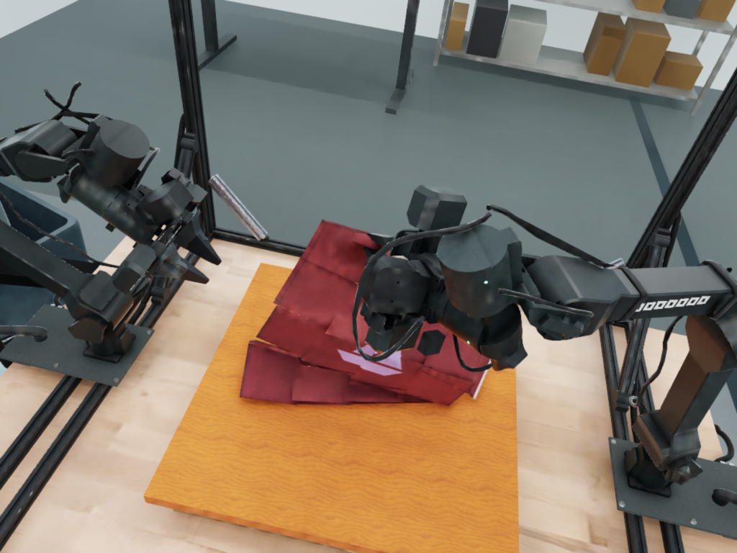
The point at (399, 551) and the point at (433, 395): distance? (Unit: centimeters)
23.1 cm.
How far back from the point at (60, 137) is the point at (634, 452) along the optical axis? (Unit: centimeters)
17.3 cm.
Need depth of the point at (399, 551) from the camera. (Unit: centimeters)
70.1 cm.
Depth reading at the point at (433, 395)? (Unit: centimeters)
85.0 cm.
